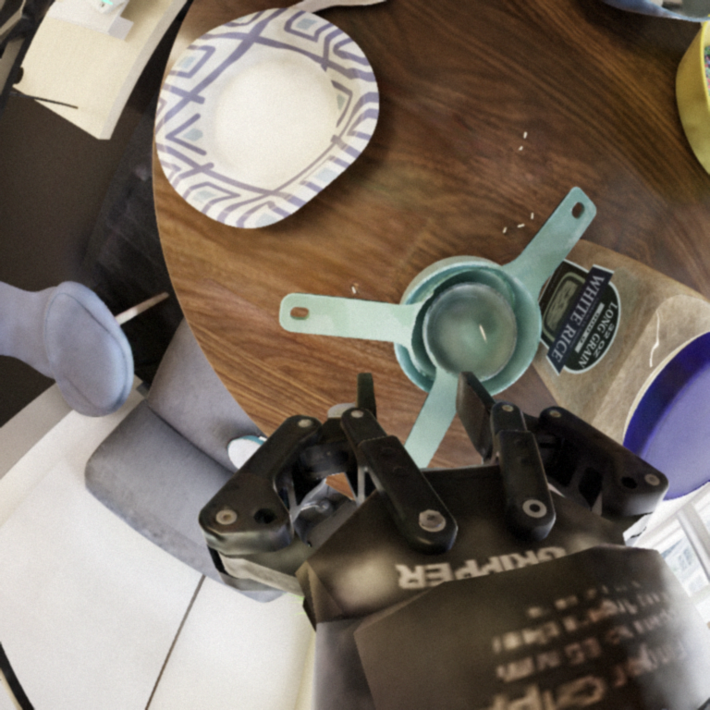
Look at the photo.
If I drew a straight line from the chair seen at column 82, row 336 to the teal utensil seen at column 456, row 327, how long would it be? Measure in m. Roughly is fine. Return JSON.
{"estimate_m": 1.42}
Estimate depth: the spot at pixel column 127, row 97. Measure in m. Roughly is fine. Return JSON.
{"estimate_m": 0.41}
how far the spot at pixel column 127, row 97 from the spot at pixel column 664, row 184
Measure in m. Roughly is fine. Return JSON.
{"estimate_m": 0.76}
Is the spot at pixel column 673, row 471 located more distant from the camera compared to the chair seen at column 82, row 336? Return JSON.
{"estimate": false}
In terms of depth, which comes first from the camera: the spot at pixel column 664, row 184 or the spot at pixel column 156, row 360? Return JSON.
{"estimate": "spot at pixel column 664, row 184"}
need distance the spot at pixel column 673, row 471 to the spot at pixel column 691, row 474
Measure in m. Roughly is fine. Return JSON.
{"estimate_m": 0.02}
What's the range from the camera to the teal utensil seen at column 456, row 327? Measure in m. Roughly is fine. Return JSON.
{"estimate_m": 0.24}
